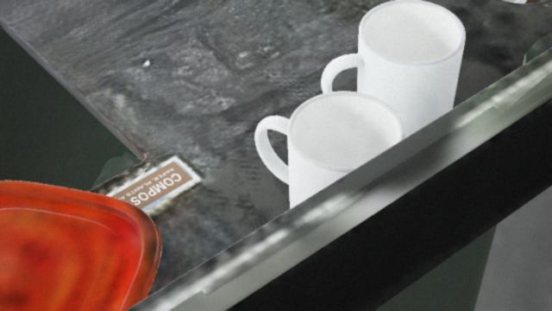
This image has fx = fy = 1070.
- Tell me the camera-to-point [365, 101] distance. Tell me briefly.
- Somewhere near 74.2 centimeters.
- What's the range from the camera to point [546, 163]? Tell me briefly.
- I'd estimate 77.2 centimeters.
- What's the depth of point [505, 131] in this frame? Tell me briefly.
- Estimated at 70.0 centimeters.
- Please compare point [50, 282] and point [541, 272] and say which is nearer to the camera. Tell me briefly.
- Pretty sure it's point [50, 282].
